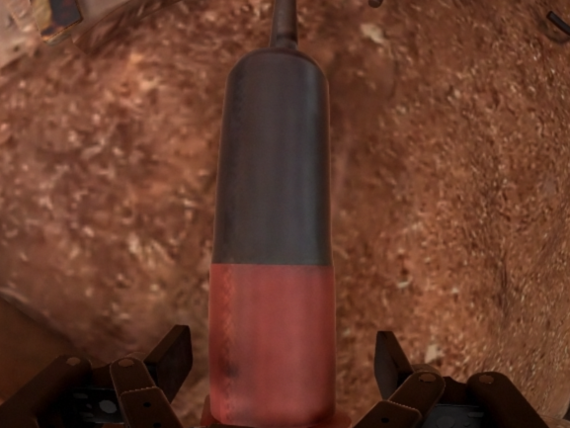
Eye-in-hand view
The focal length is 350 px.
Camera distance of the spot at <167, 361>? 11.8 centimetres
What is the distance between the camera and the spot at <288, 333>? 12.3 centimetres
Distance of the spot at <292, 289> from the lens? 12.6 centimetres
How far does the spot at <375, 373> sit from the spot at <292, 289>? 5.5 centimetres
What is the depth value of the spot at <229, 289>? 12.7 centimetres
